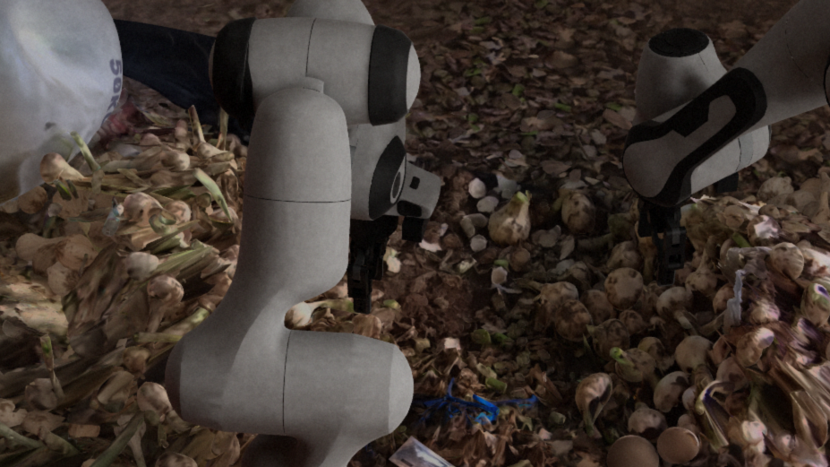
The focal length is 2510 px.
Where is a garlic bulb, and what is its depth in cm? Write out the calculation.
Pixel: (662, 395)
Endpoints: (660, 410), (680, 371)
Apparent size = sqrt((680 - 660)^2 + (410 - 371)^2) = 44 px
True size: about 5.6 cm
Distance from the camera = focal length * true size / apparent size = 2510 * 5.6 / 44 = 319.5 cm
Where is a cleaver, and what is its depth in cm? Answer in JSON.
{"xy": [419, 454], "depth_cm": 316.5}
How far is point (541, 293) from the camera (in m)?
3.346
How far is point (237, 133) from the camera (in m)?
3.567
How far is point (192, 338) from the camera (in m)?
2.574
